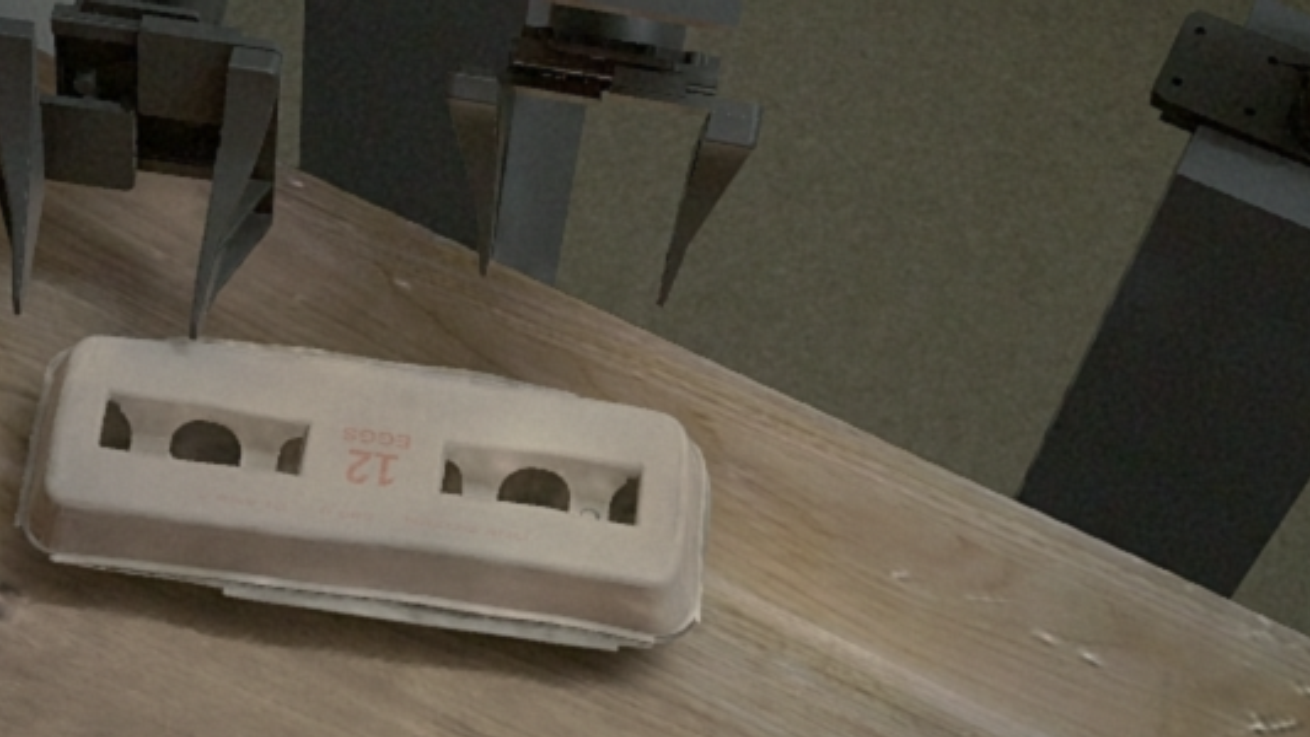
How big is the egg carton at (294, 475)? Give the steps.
Physical size ≈ 29.3 cm
Opposite edges: (30, 438), (707, 534)
Apparent size = √((707 − 30)² + (534 − 438)²) = 684 px
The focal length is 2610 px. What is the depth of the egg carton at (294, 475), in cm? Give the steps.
Depth = focal length × physical size / apparent size = 2610 × 29.3 / 684 = 111.8 cm
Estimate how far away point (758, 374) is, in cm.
230.8
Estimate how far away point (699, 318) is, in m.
2.336
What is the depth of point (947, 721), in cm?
115.2
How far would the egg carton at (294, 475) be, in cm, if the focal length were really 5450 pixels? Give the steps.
Depth = focal length × physical size / apparent size = 5450 × 29.3 / 684 = 233.5 cm
